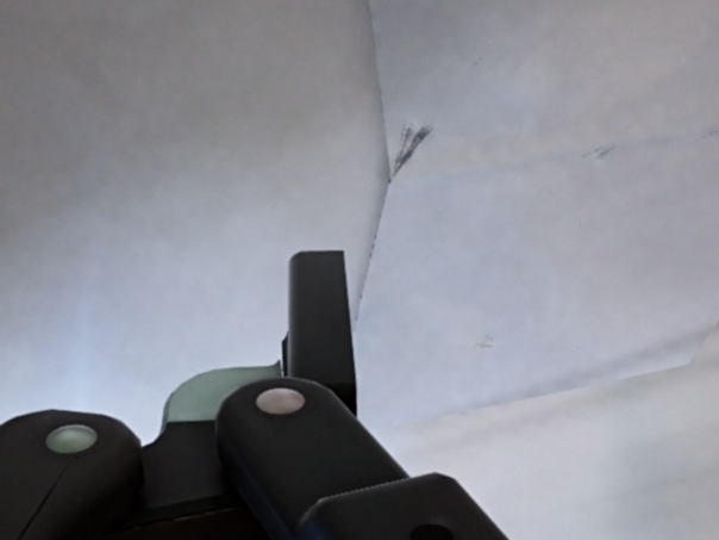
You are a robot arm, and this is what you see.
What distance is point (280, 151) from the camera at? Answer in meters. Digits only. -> 0.247
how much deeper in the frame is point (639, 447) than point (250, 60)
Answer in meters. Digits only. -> 0.152
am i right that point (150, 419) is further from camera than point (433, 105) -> Yep.
